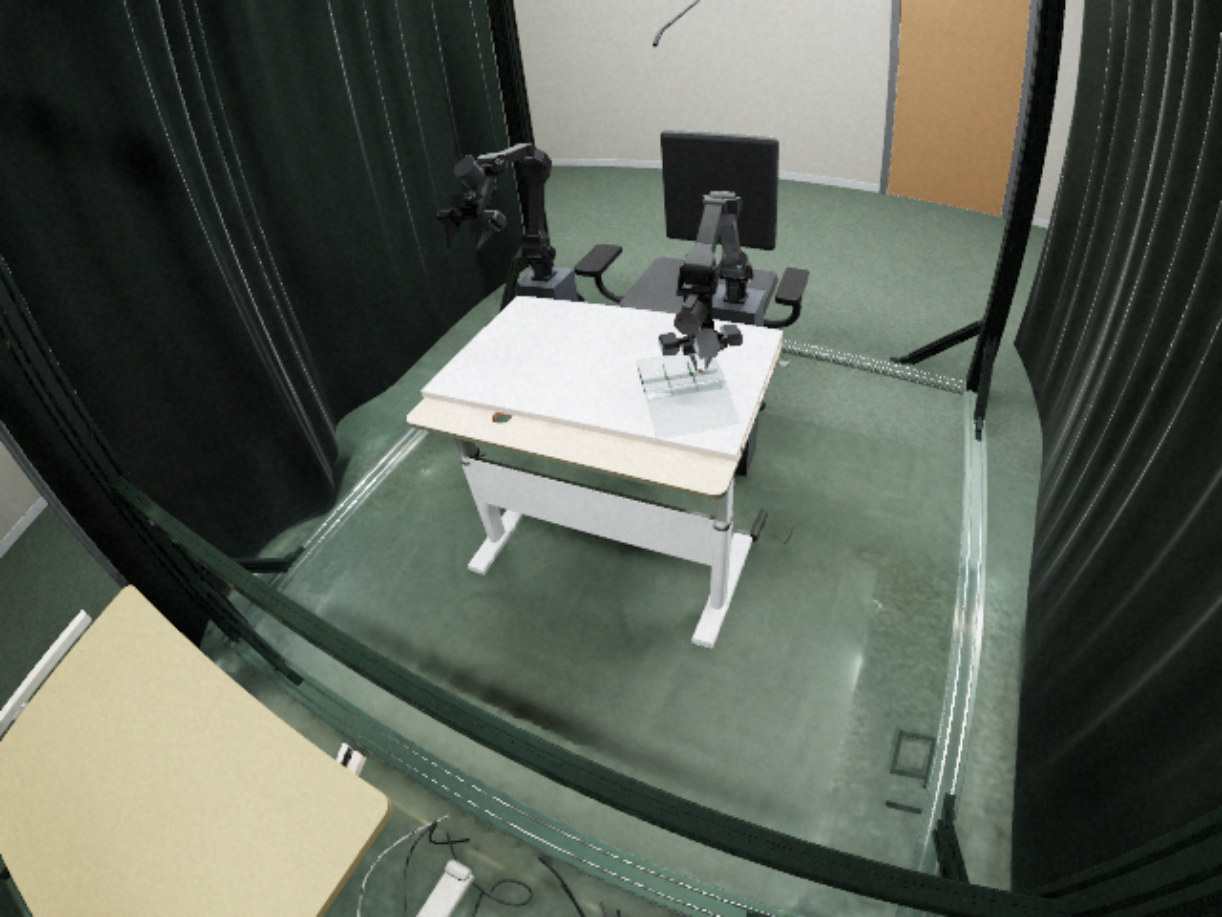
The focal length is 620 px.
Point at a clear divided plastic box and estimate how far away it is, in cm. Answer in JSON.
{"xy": [703, 402], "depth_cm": 132.2}
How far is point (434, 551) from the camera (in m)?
1.94
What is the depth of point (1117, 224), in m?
1.39
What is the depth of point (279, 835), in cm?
64.2
